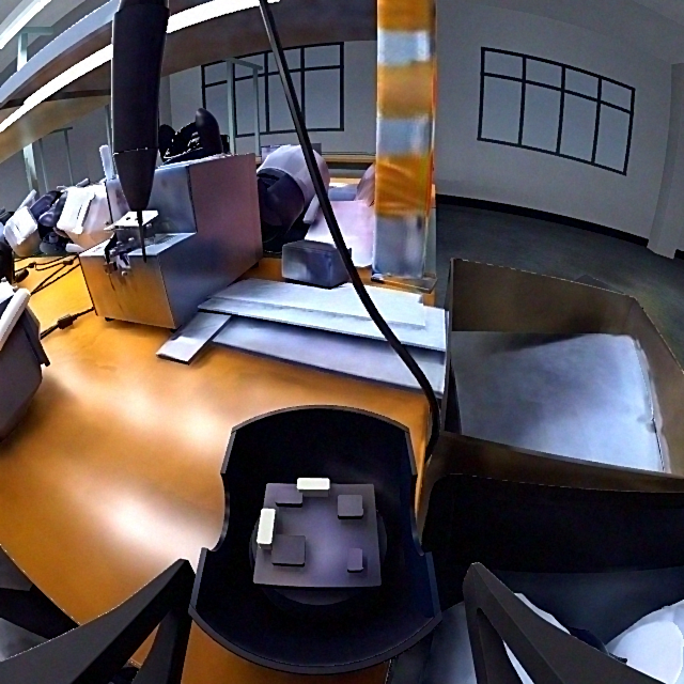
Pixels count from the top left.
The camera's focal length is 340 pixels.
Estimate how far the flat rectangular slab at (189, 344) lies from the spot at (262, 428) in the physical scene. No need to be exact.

16 centimeters

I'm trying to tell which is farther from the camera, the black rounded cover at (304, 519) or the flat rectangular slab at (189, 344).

the flat rectangular slab

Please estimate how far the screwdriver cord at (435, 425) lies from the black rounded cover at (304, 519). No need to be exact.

11 centimeters

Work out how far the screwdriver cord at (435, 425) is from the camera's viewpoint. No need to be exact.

20 centimeters

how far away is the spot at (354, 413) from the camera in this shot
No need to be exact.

14 centimeters

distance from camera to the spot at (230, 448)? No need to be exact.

12 centimeters

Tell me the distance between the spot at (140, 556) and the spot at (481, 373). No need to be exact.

59 centimeters

